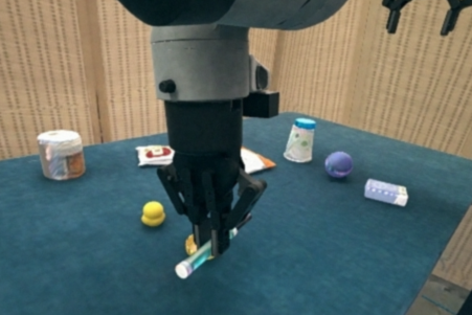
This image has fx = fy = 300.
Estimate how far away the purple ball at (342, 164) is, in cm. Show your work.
Actual span: about 5.5 cm
Edge pixels: (325, 164), (352, 164)
Span in the image = 352 - 325 = 27 px
Depth = focal length * actual span / span in the image = 300 * 5.5 / 27 = 61.1 cm
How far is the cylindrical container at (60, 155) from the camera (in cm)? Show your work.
Actual span: about 6.8 cm
Edge pixels: (59, 143), (64, 179)
Span in the image = sqrt((64 - 59)^2 + (179 - 143)^2) = 36 px
Depth = focal length * actual span / span in the image = 300 * 6.8 / 36 = 56.7 cm
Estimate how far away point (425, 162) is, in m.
0.824
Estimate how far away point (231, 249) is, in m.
0.419
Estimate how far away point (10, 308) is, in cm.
30.5
